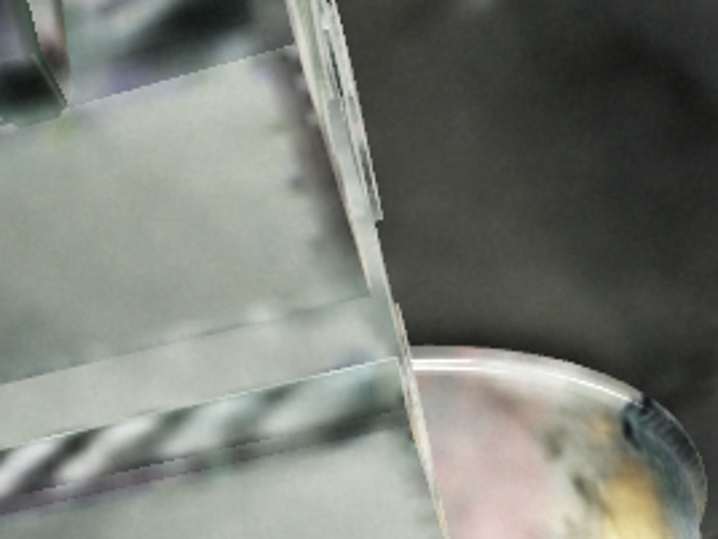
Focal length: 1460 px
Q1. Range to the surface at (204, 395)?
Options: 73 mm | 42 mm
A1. 73 mm

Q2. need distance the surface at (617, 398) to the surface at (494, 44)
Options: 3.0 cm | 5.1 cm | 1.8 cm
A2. 5.1 cm

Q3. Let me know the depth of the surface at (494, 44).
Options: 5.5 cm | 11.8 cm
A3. 11.8 cm

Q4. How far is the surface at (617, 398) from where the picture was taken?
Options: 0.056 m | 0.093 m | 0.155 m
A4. 0.155 m

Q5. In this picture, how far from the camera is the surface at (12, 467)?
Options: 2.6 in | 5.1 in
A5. 2.6 in

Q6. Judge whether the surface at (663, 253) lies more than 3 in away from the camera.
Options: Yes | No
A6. Yes

